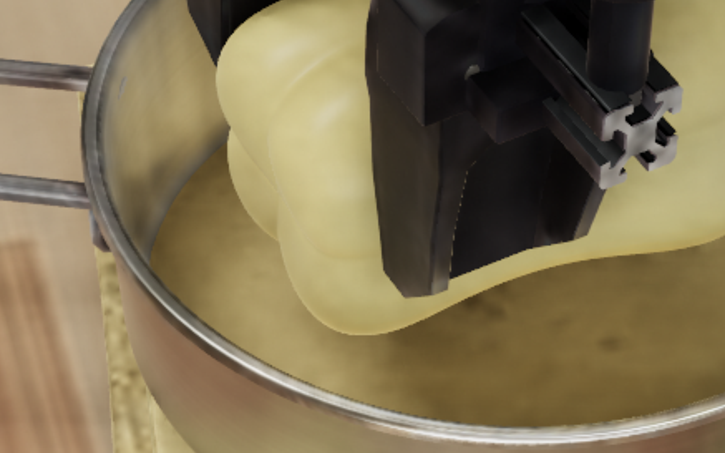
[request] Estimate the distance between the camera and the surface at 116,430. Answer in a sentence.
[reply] It's roughly 466 mm from the lens.
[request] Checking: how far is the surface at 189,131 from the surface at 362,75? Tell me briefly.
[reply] 59 mm or so.
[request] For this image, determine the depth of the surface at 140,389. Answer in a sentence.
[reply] It's 471 mm away.
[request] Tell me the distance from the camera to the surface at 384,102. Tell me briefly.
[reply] Maybe 416 mm.
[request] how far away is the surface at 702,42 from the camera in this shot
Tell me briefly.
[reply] Maybe 437 mm.
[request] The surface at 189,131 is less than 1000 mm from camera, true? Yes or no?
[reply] yes
